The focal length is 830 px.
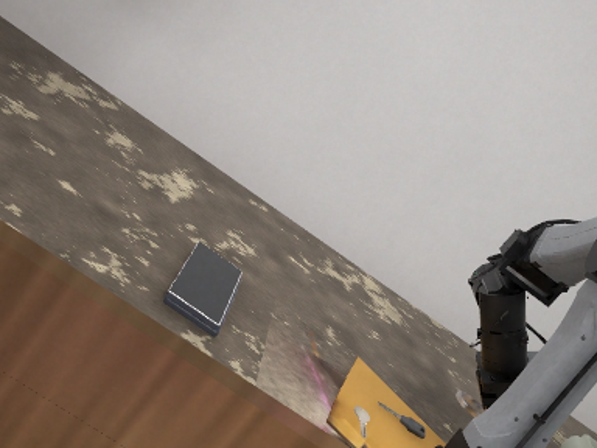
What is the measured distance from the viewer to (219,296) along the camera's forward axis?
1.037m

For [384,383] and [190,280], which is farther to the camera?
[384,383]

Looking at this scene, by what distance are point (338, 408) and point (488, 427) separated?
281mm

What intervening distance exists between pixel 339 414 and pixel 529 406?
1.000 feet

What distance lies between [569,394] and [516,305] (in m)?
0.260

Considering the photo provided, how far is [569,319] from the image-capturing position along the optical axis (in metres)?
0.786

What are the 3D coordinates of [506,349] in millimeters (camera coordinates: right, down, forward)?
(257, 155, 1028)

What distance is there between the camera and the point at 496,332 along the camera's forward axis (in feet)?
3.370

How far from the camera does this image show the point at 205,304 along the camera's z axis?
999mm

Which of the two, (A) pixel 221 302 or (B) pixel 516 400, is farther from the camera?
(A) pixel 221 302

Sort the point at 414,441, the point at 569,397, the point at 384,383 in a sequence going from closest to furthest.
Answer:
the point at 569,397
the point at 414,441
the point at 384,383

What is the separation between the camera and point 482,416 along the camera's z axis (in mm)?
810

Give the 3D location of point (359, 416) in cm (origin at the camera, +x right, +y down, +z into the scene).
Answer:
(7.7, 24.1, 104.3)

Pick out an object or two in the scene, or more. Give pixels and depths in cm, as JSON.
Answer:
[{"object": "black mobile phone", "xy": [199, 294], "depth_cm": 100.8}, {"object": "yellow board", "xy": [356, 391], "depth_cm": 109.6}, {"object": "key", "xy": [420, 430], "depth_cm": 111.0}]

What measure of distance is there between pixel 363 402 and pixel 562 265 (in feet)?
1.039

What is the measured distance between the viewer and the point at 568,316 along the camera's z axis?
0.794 metres

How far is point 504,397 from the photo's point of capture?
0.805 meters

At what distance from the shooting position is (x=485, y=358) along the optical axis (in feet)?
3.440
